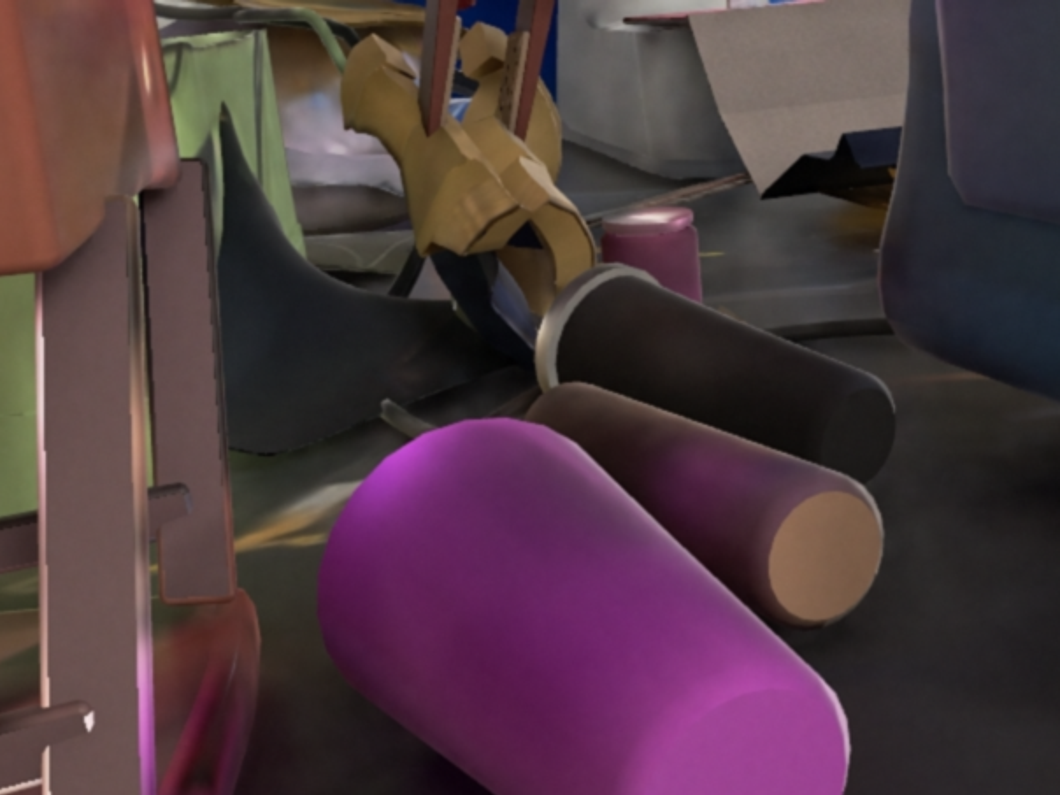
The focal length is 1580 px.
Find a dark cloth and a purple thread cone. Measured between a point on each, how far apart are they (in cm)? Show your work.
Dark cloth: at (285, 311), depth ≈ 52.0 cm
Purple thread cone: at (508, 608), depth ≈ 22.7 cm
Offset in the image plane ≈ 10.9 cm
Depth offset = 52.0 − 22.7 = 29.3 cm
Total distance = √(offset in the image plane² + depth offset²) = √(10.9² + 29.3²) = 31.3 cm
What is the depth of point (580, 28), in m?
1.127
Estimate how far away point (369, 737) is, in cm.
28.4
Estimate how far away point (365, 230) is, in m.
0.850
